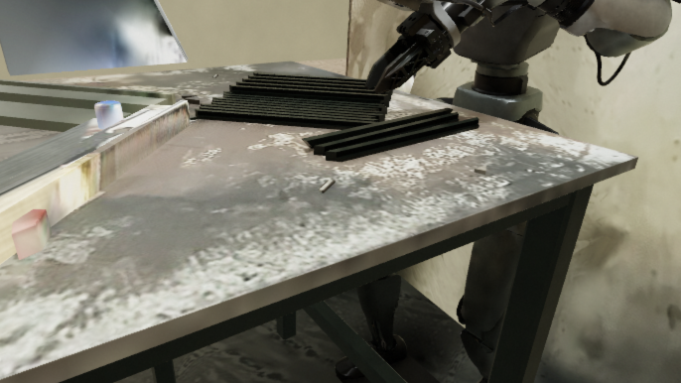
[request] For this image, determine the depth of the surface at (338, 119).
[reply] By my estimate, the surface at (338, 119) is 557 millimeters from the camera.
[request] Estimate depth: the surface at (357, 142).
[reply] The surface at (357, 142) appears at a camera distance of 493 millimeters.
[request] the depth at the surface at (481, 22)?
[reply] Relative to the camera, the surface at (481, 22) sits at a depth of 727 millimeters.
